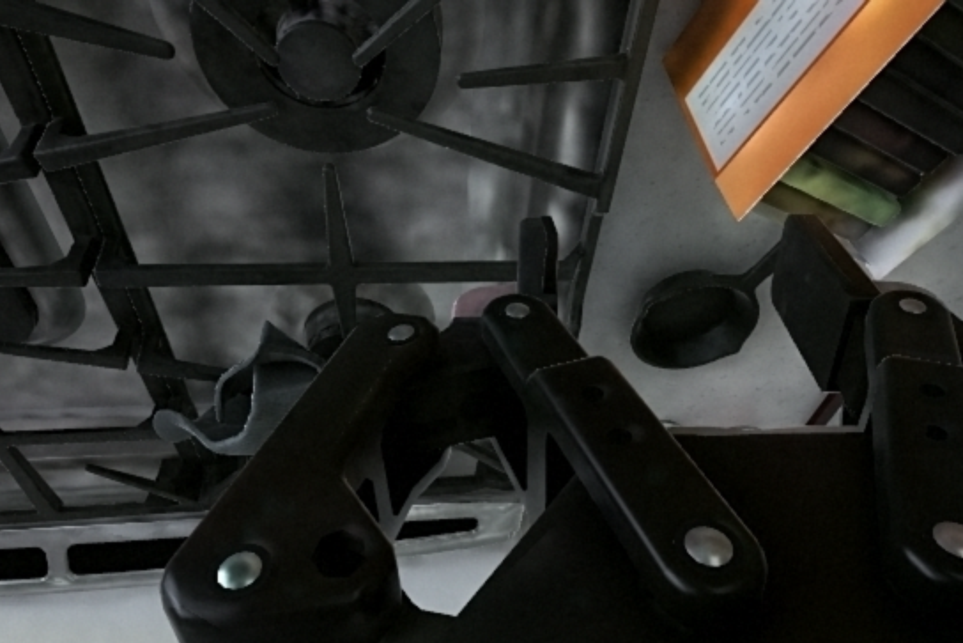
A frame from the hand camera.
- how far ahead of the gripper tips is the green packet seen at x=825, y=179 along its axis
- 15.3 cm
- Is the green packet seen at x=825, y=179 found on the right side of the jaws from the camera's view?
- yes
- In the left-right direction, how far is the small black pan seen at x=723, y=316 from the fingers?
- 11.8 cm to the right
- Teleop here — fingers closer to pixel x=917, y=101 or pixel x=38, y=80?
- pixel x=917, y=101
- Would you say pixel x=280, y=289 is left or right of the gripper?
- left
